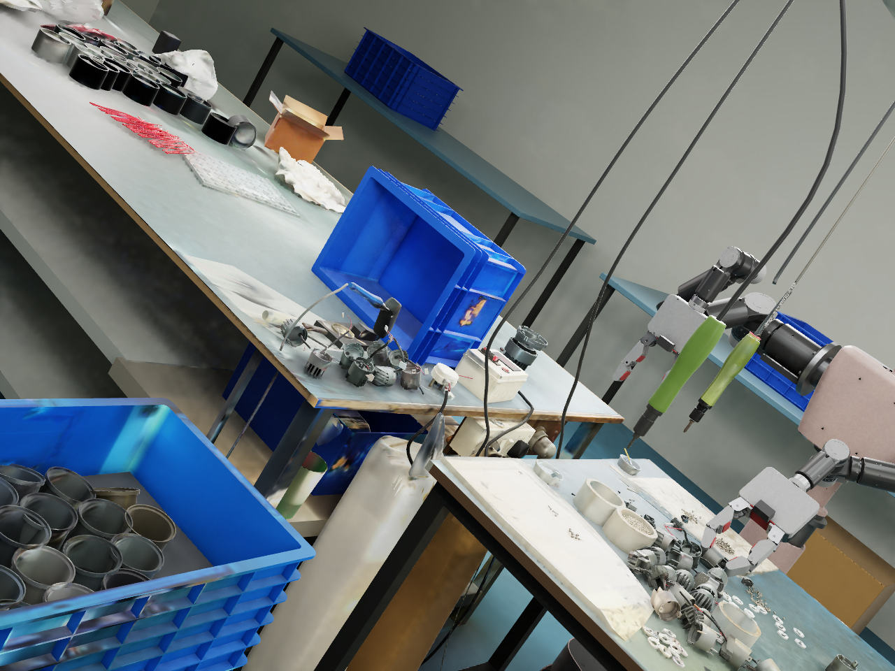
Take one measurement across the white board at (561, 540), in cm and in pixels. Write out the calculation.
Physical size ≈ 44.6 cm
Edge pixels: (475, 457), (645, 621)
Size in the image = √((645 - 475)² + (621 - 457)²) = 236 px
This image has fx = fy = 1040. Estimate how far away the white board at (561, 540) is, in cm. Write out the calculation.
Distance from the camera = focal length × physical size / size in the image = 1040 × 44.6 / 236 = 196.5 cm
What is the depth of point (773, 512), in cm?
224.9
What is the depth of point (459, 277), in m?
2.313
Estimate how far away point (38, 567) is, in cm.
161.0
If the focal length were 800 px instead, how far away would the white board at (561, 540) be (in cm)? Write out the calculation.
Distance from the camera = focal length × physical size / size in the image = 800 × 44.6 / 236 = 151.2 cm
